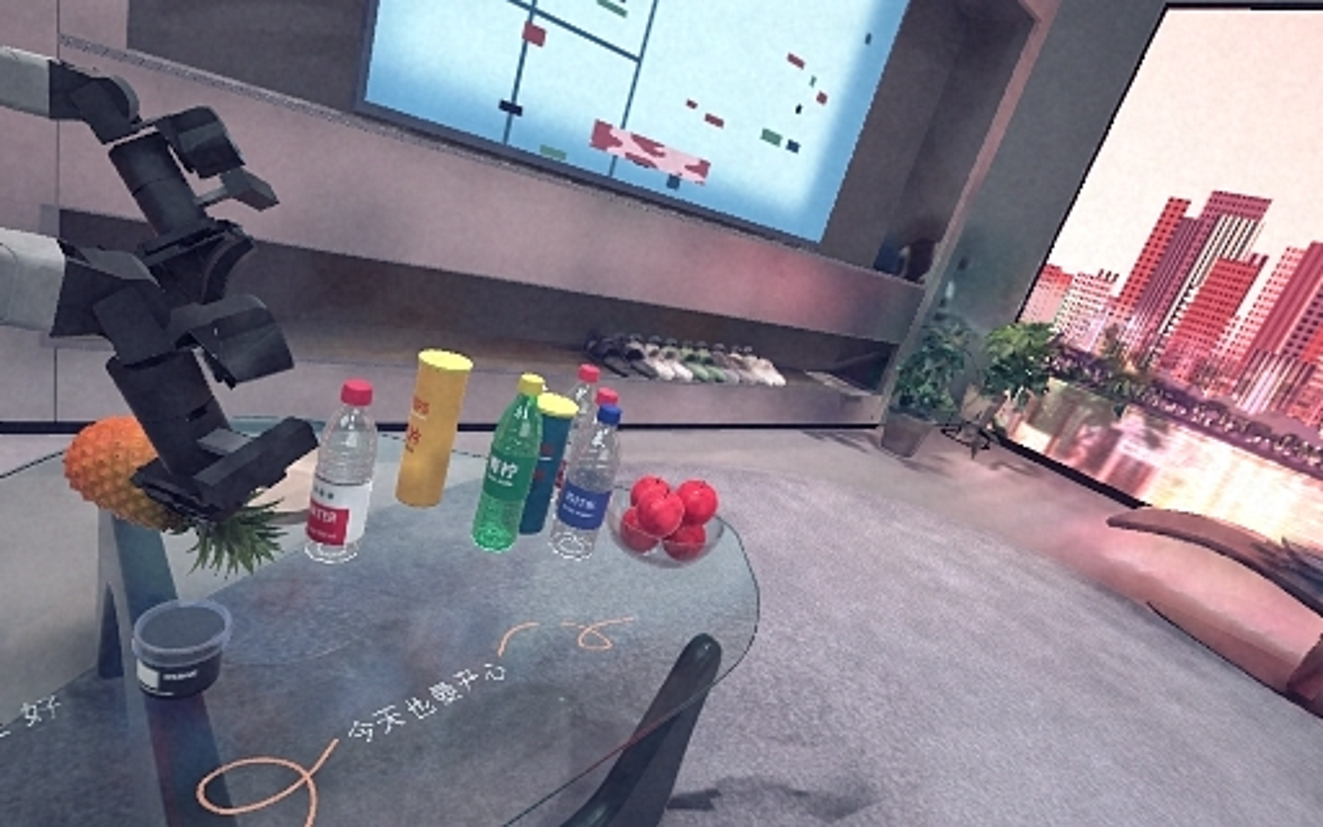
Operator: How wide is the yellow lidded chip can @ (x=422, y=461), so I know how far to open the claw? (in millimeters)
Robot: 66 mm.
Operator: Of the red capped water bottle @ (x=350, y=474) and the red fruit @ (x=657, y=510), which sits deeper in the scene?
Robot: The red fruit.
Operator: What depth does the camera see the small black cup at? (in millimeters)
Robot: 571 mm.
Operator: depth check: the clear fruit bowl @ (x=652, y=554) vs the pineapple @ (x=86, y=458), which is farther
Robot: The clear fruit bowl.
